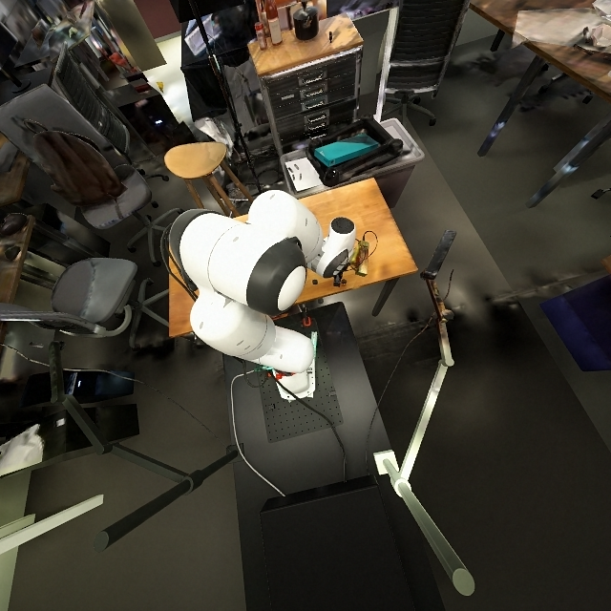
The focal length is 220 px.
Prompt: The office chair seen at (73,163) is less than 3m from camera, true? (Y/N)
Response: Y.

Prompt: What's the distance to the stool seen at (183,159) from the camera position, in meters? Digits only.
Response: 1.43

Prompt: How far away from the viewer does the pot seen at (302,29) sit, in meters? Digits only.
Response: 1.44

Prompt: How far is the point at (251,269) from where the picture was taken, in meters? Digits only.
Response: 0.27

